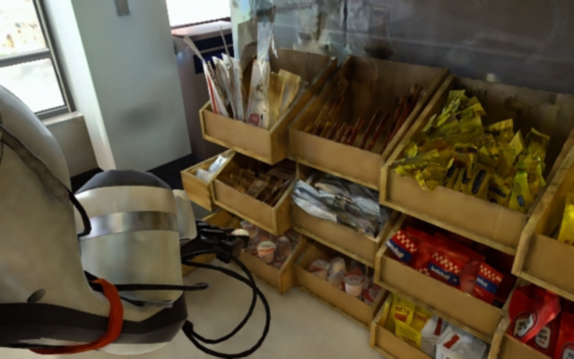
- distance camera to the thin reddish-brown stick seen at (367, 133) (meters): 0.60
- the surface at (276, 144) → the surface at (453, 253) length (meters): 0.28
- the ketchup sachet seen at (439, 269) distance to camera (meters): 0.51
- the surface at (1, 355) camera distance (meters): 0.66
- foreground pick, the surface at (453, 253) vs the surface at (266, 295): surface at (453, 253)
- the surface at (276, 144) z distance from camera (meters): 0.61
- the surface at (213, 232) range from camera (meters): 0.64
